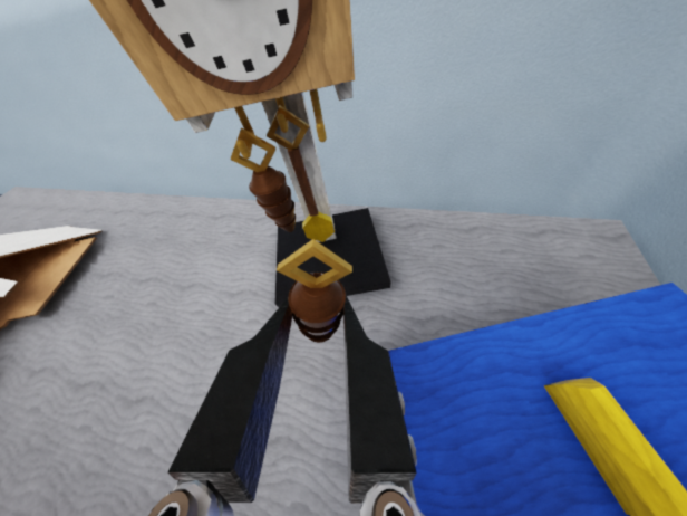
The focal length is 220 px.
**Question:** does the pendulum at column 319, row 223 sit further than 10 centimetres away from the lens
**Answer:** yes

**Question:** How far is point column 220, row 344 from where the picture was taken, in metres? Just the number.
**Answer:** 0.198

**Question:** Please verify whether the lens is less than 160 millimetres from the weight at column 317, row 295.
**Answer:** yes

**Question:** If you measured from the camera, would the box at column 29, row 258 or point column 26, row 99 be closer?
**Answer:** box at column 29, row 258

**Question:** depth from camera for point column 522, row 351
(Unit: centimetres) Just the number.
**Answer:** 11.6

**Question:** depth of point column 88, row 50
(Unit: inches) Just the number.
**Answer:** 12.2

